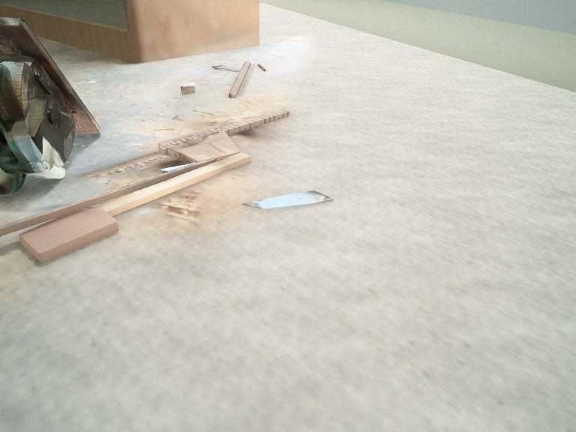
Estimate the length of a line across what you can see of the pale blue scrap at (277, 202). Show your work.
Actual span ≈ 11.8 cm
Endpoints: (251, 206), (325, 195)
Span in pixels = √((325 − 251)² + (206 − 195)²) = 75 px
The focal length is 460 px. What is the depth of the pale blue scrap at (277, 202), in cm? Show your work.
Depth = focal length × actual span / span in pixels = 460 × 11.8 / 75 = 72.4 cm
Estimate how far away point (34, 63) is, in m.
0.659
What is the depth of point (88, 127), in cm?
87.4
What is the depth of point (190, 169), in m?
0.751
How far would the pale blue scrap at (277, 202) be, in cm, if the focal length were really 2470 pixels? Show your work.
Depth = focal length × actual span / span in pixels = 2470 × 11.8 / 75 = 388.6 cm
